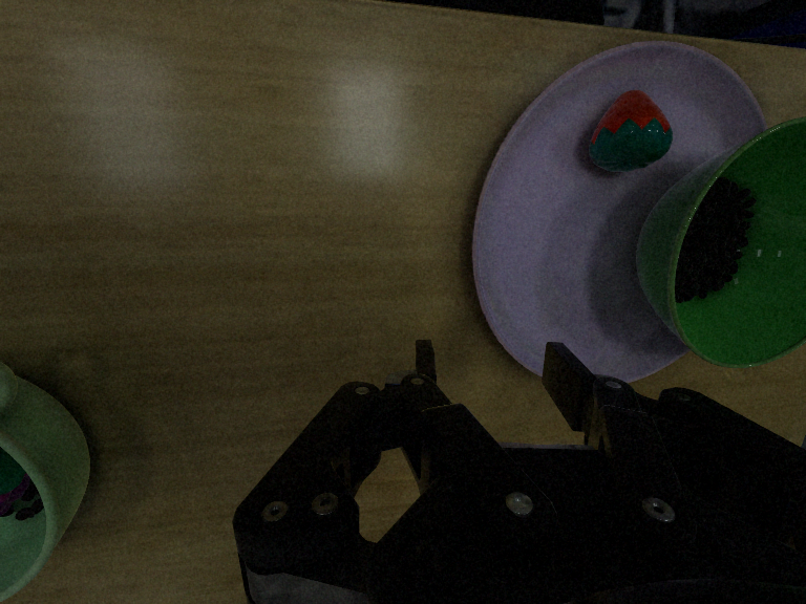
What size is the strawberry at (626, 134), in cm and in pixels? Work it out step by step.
Actual size ≈ 4.5 cm
Edge pixels: (605, 113), (654, 162)
Apparent size = √((654 − 605)² + (162 − 113)²) = 69 px
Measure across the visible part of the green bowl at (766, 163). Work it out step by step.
Actual size ≈ 14.3 cm
Edge pixels: (720, 153), (720, 365)
Apparent size = 365 − 153 = 212 px
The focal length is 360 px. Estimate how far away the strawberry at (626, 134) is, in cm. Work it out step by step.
Distance from the camera = focal length × actual size ÷ apparent size = 360 × 4.5 ÷ 69 = 23.5 cm
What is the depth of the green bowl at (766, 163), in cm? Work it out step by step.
Distance from the camera = focal length × actual size ÷ apparent size = 360 × 14.3 ÷ 212 = 24.3 cm
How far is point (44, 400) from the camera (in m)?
0.220
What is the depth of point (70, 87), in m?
0.194
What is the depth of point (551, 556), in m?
0.065
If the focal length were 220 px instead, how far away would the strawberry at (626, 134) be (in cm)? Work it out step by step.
Distance from the camera = focal length × actual size ÷ apparent size = 220 × 4.5 ÷ 69 = 14.3 cm
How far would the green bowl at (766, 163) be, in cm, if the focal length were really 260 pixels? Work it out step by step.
Distance from the camera = focal length × actual size ÷ apparent size = 260 × 14.3 ÷ 212 = 17.5 cm
